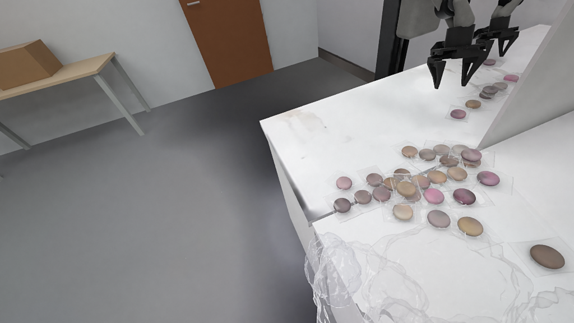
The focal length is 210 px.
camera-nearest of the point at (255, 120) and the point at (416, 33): The point at (416, 33)
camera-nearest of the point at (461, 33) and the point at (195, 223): The point at (461, 33)
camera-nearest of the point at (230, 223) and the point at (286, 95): The point at (230, 223)
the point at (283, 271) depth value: 1.16 meters
